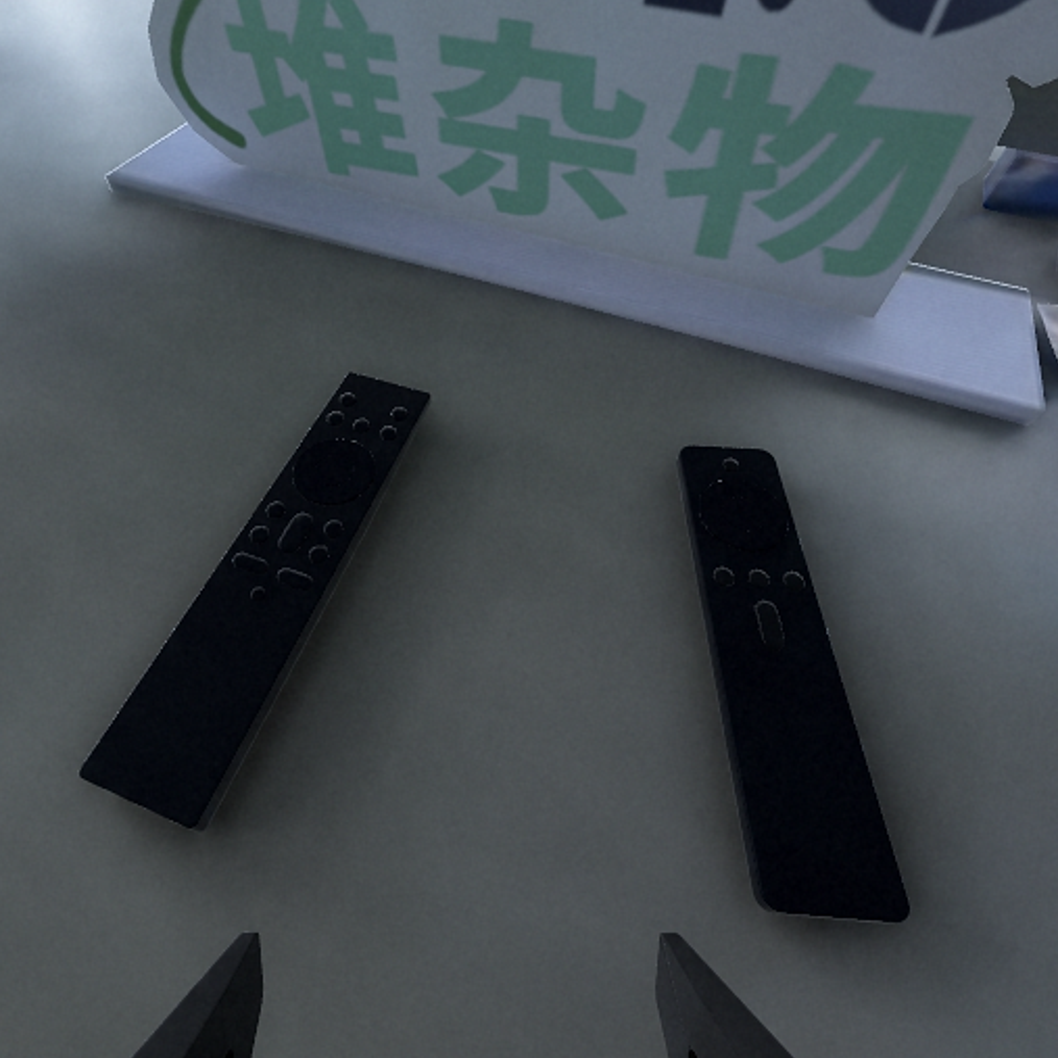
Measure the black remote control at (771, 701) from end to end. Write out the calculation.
Actual span ≈ 14.9 cm
Endpoints: (695, 444), (837, 920)
Span in the image = sqrt((837 - 695)^2 + (920 - 444)^2) = 497 px
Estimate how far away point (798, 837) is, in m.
0.167
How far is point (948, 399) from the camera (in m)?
0.278
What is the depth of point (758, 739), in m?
0.182
